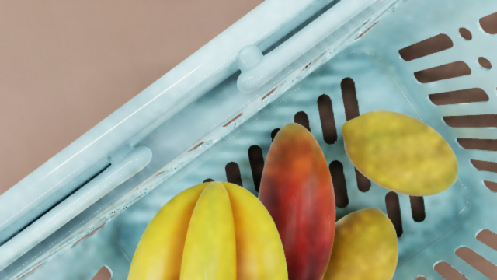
the yellow lemon at <374, 147> max extent:
8.2 centimeters
the yellow lemon at <374, 147>_width:
5.2 centimeters
the yellow lemon at <374, 147> depth estimate:
23.6 centimeters
